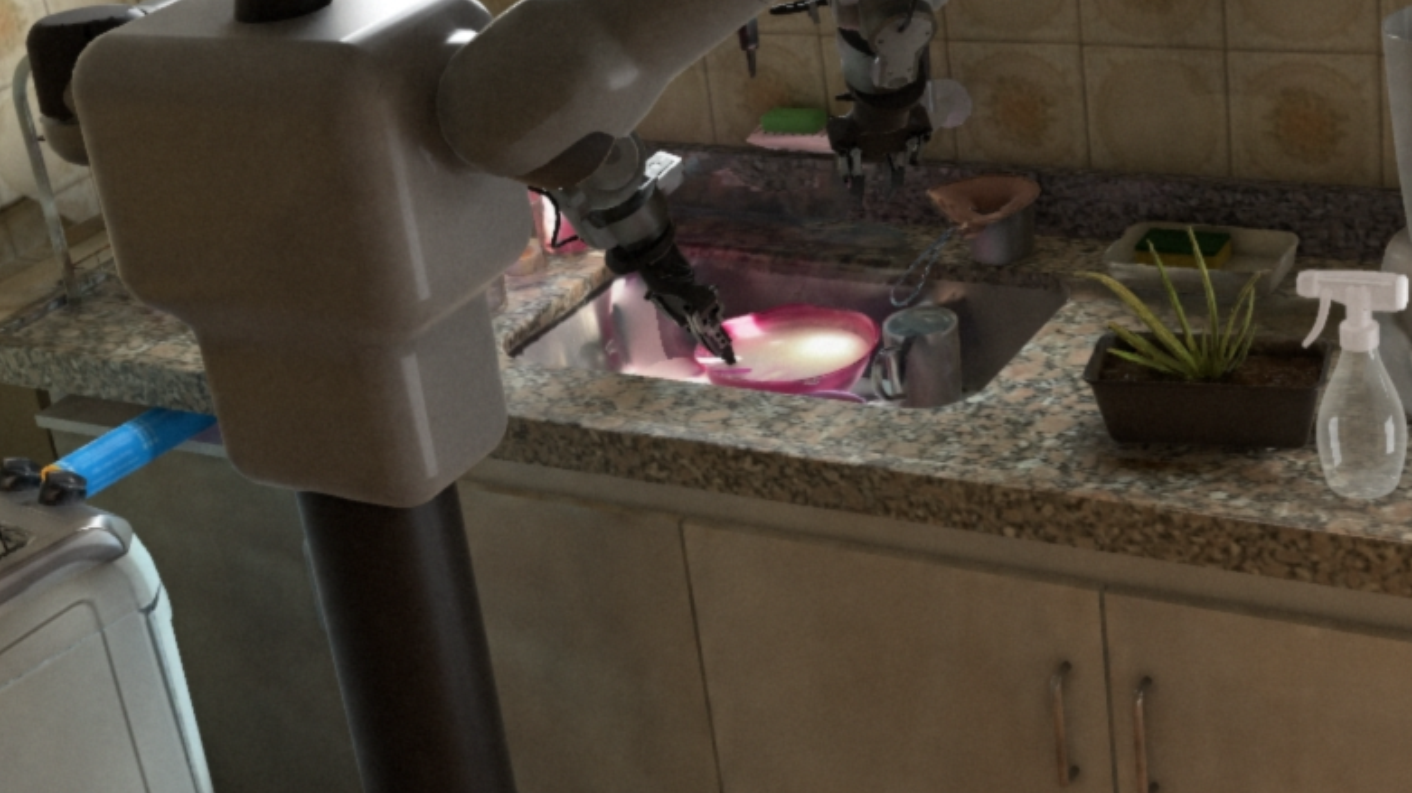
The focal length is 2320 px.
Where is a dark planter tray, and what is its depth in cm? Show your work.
Location: (1159, 371)
Opposite edges: (1111, 332), (1332, 341)
Span in pixels = √((1332 - 1111)² + (341 - 332)²) = 221 px
Real span ≈ 18.6 cm
Distance = focal length · real span / span in pixels = 2320 · 18.6 / 221 = 195.3 cm
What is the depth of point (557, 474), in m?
2.287
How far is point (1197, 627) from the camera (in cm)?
195.2
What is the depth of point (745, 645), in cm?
223.0
